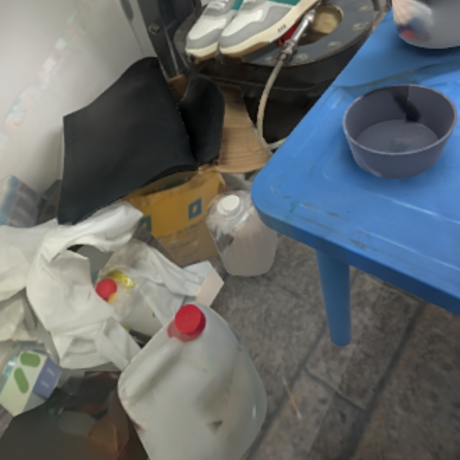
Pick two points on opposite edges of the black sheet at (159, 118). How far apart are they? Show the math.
True size ≈ 36.7 cm
Opposite edges: (64, 161), (222, 91)
Apparent size = sqrt((222 - 64)^2 + (161 - 91)^2) = 173 px
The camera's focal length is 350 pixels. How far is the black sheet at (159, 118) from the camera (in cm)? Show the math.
Distance from the camera = focal length * true size / apparent size = 350 * 36.7 / 173 = 74.2 cm
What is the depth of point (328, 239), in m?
0.277
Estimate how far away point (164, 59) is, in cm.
93.3
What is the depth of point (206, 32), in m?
0.671
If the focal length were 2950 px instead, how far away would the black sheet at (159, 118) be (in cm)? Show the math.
Distance from the camera = focal length * true size / apparent size = 2950 * 36.7 / 173 = 625.8 cm
